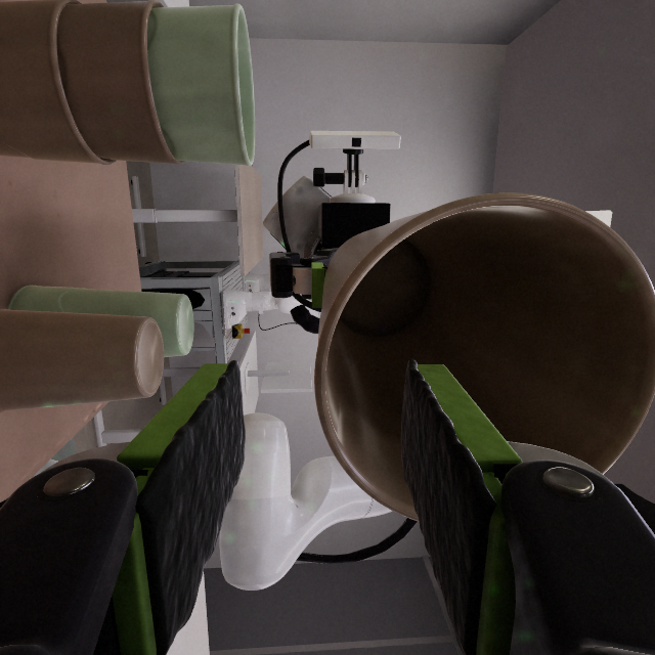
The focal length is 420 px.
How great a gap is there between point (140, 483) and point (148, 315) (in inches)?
15.92

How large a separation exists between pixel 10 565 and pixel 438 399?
0.056 metres

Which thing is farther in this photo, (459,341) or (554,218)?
(459,341)

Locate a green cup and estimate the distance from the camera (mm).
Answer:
[188,64], 225 mm

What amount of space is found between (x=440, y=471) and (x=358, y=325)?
204mm

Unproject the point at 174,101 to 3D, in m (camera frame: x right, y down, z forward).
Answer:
(-0.085, -0.125, 0.232)

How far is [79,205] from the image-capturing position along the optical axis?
545 millimetres

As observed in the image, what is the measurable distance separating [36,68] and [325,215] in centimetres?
20.1

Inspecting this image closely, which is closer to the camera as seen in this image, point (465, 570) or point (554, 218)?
point (465, 570)

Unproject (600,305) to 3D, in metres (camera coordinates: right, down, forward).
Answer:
(0.078, -0.006, 0.120)

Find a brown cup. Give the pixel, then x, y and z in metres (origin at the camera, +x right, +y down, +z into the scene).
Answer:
(113, 61), at (-0.114, -0.141, 0.221)

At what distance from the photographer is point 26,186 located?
43.9 cm

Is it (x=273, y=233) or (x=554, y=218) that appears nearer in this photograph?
(x=554, y=218)

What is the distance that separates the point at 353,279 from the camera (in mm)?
96

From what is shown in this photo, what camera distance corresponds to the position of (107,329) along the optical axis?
12.62 inches

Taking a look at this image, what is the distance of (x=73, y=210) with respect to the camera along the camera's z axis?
1.739 feet

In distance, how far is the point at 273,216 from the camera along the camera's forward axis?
401mm

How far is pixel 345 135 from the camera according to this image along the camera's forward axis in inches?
13.37

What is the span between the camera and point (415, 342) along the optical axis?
0.782ft
